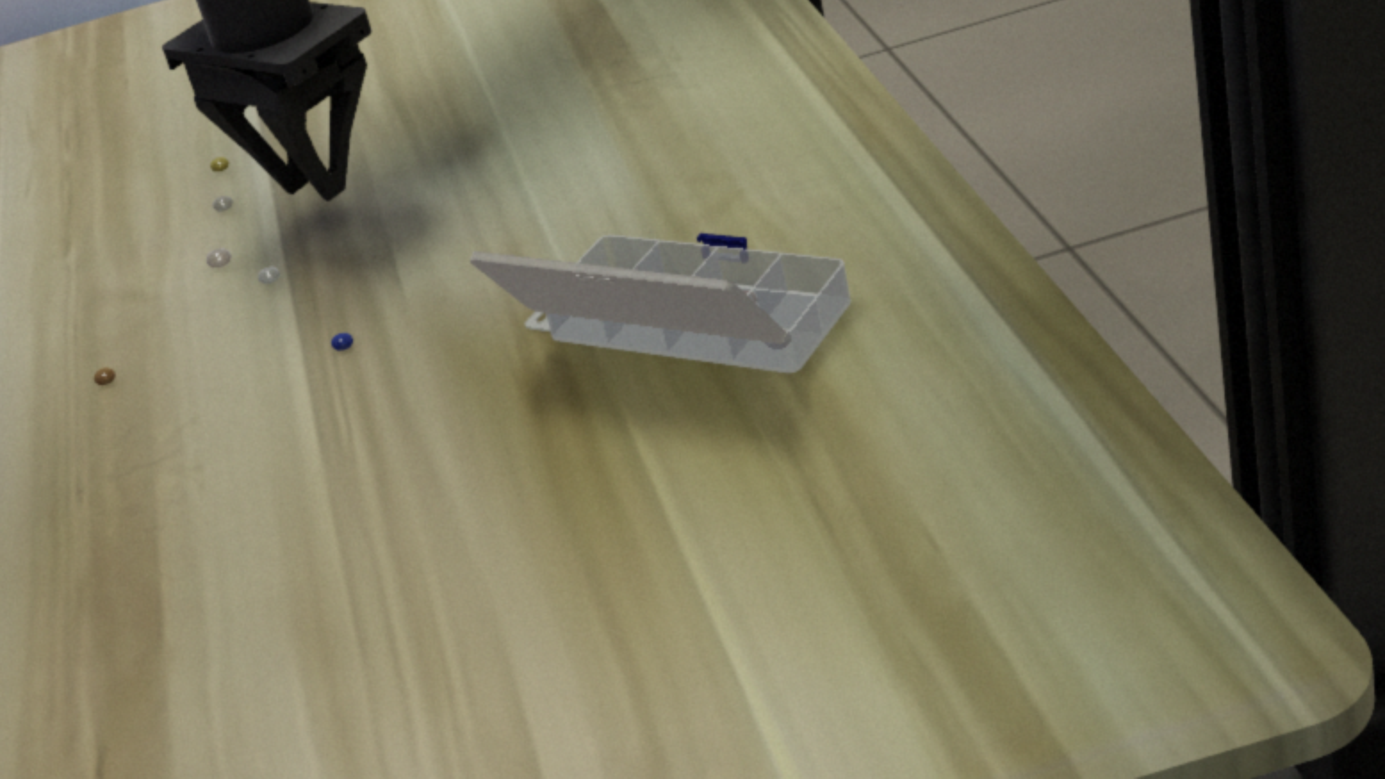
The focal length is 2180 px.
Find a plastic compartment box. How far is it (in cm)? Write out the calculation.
Position in the image: (647, 307)
Edges: (472, 264), (841, 315)
Span in the image = √((841 - 472)² + (315 - 264)²) = 373 px
Real span ≈ 17.2 cm
Distance from the camera = focal length · real span / span in the image = 2180 · 17.2 / 373 = 100.5 cm
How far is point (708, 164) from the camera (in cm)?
117.6
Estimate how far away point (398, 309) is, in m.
1.119
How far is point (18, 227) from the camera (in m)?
1.313
